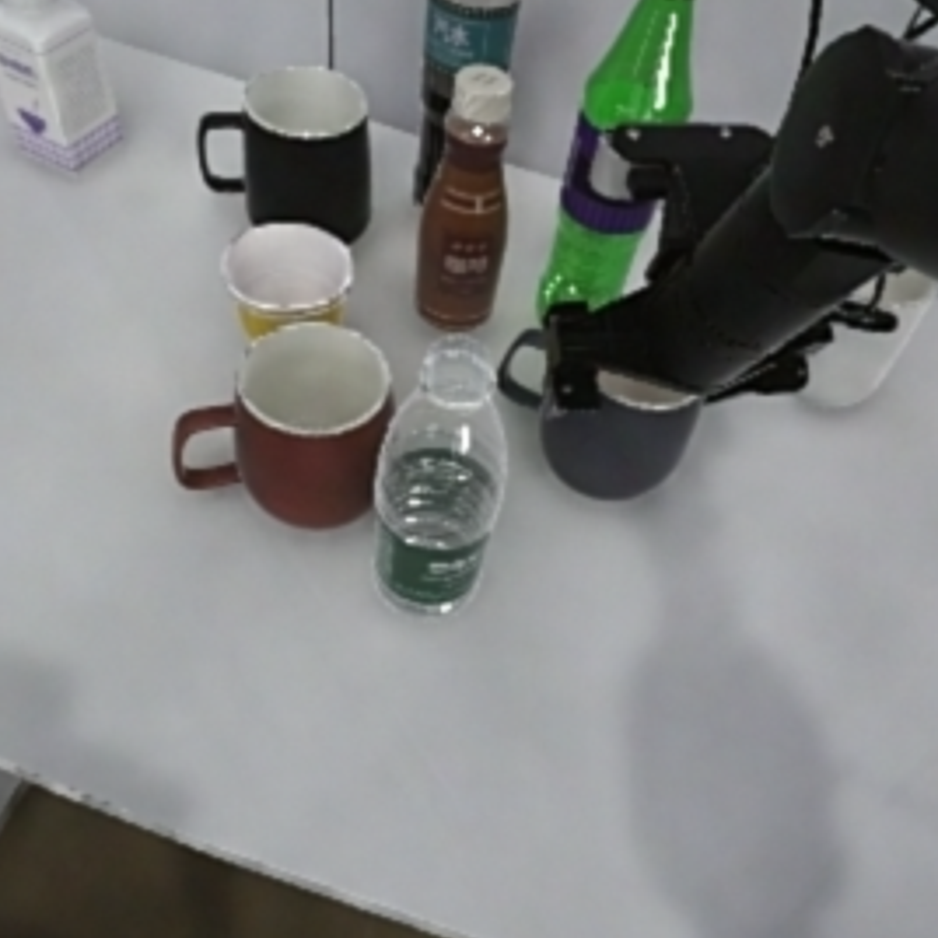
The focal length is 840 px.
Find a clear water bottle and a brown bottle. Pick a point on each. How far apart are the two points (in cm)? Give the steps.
Clear water bottle: pixel (432, 460), depth ~ 34.8 cm
Brown bottle: pixel (442, 239), depth ~ 51.4 cm
Difference across the image ~ 15.5 cm
Depth difference = 51.4 - 34.8 = 16.6 cm
Distance = sqrt(difference across the image**2 + depth difference**2) = sqrt(15.5**2 + 16.6**2) = 22.7 cm
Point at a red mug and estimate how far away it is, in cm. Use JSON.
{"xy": [306, 435], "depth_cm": 40.9}
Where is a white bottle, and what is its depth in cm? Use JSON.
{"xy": [50, 33], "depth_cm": 55.0}
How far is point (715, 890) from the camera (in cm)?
40.2
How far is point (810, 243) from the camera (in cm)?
28.4
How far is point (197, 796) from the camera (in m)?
0.398
